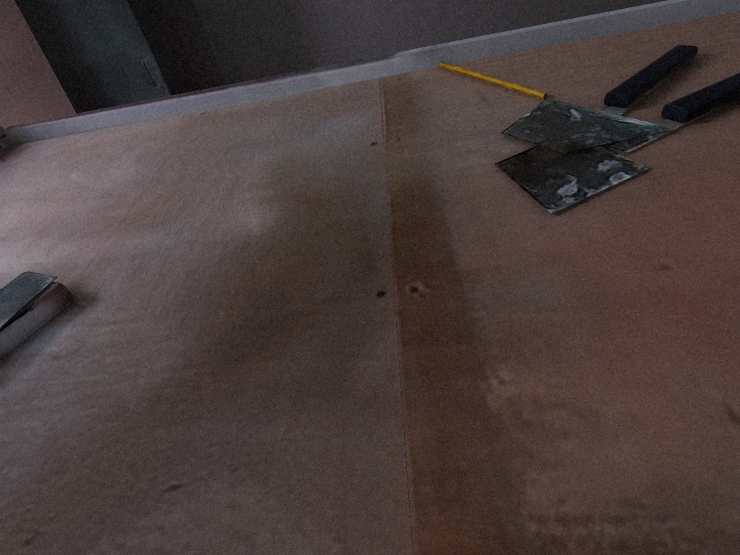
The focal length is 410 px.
Could you estimate how far point <624, 176> is from the camera?
A) 3.4 inches
B) 14.0 inches
C) 8.7 inches
D) 5.4 inches
Answer:
B
I'd like the distance from the camera to the yellow pencil @ <517, 87>.
A) 39.3 inches
B) 5.7 inches
C) 20.6 inches
D) 10.8 inches
Answer:
C
Depth of the scraper @ <555, 126> from the viewer?
A) 8.9 inches
B) 17.1 inches
C) 63.2 inches
D) 32.9 inches
Answer:
B
How far does point <622, 168> lie from the point of view of this shot?
A) 31.1 inches
B) 14.3 inches
C) 67.5 inches
Answer:
B
Distance, the yellow pencil @ <517, 87> to the scraper @ <555, 126>?
A) 12.0 inches
B) 4.8 inches
C) 7.6 inches
D) 3.0 inches
Answer:
B
Depth order question: does point <516, 90> come after point <717, 85> going away from the camera?
A) Yes
B) No
Answer:
A
